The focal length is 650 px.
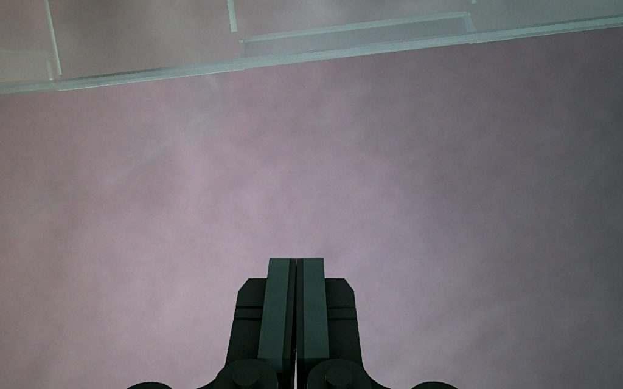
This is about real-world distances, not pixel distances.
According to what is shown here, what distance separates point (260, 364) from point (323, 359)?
0.043ft

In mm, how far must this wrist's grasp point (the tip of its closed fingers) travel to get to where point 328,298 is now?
12

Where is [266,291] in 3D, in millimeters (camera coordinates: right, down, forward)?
(-10, 22, 148)

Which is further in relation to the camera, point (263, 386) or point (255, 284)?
point (255, 284)

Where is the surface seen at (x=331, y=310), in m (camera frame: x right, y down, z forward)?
(0.005, 0.027, 0.148)

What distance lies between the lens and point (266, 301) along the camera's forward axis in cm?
14.4

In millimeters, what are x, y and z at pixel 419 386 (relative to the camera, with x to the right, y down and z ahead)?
(20, 36, 122)

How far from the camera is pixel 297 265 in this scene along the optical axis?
0.156m

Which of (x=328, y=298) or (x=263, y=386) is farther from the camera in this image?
(x=328, y=298)

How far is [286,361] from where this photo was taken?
0.130 m

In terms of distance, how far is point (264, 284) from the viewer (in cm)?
15.6

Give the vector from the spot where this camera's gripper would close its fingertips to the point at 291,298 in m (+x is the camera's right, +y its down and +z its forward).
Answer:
(-0.001, -0.004, -0.015)

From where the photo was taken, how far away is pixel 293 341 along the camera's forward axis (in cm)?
14.5

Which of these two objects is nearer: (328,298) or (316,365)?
(316,365)

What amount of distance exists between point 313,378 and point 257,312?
28 mm

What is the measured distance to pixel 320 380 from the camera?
123 mm

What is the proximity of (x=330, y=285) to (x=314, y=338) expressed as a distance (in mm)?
23

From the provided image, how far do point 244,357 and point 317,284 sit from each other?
25mm

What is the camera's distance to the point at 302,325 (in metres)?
0.138

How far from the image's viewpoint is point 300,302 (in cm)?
14.4

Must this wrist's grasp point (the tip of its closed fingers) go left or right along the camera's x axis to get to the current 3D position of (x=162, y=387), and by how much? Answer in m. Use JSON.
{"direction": "left", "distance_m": 0.024}

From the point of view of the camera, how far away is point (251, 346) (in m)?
0.138
